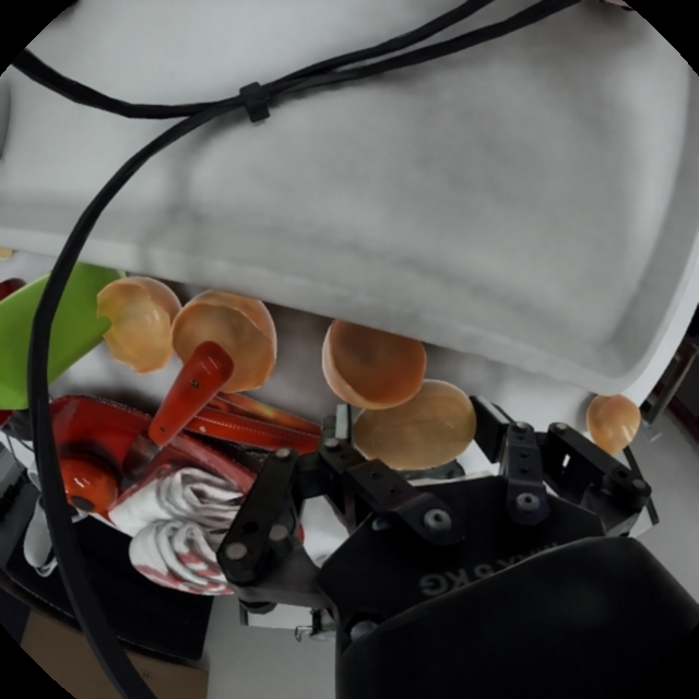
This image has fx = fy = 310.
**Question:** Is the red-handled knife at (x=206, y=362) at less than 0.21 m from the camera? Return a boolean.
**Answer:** True

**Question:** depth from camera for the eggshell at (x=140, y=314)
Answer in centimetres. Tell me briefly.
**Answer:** The eggshell at (x=140, y=314) is at a depth of 13.0 cm.

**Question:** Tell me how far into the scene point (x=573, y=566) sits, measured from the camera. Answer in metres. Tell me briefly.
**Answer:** The z-distance from the camera to point (x=573, y=566) is 0.027 m.

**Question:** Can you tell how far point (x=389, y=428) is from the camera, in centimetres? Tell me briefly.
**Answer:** Point (x=389, y=428) is at a depth of 13.3 cm.

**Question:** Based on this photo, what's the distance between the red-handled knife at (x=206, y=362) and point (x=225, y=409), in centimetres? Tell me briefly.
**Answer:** Point (x=225, y=409) lies at a distance from the red-handled knife at (x=206, y=362) of about 7.0 cm.

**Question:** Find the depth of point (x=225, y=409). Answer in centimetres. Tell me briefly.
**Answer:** Point (x=225, y=409) has a depth from the camera of 15.6 cm.

